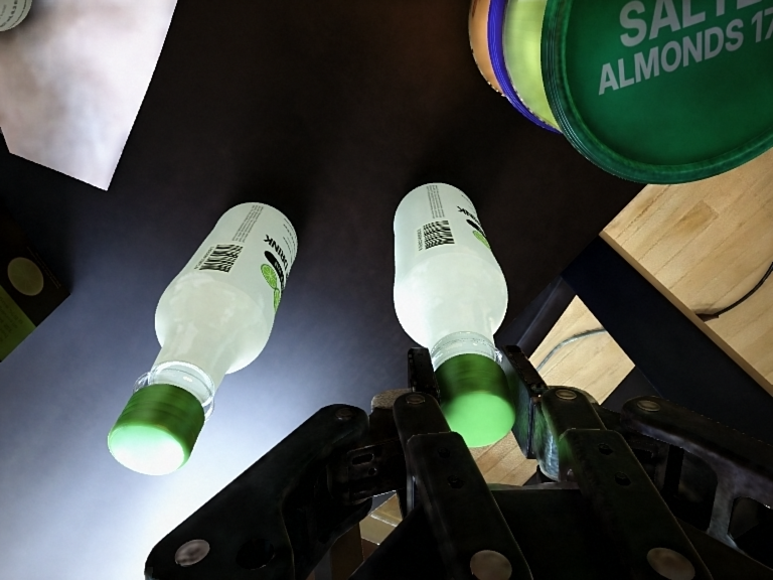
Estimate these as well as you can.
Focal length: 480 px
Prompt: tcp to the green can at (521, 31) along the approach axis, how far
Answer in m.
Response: Roughly 0.018 metres ahead of the tips.

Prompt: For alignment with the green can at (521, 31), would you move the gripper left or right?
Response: right

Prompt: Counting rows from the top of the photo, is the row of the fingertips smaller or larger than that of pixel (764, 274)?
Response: The row number is larger for the fingertips.

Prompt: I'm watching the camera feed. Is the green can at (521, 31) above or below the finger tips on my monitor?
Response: In the photo, the green can at (521, 31) is above the finger tips.

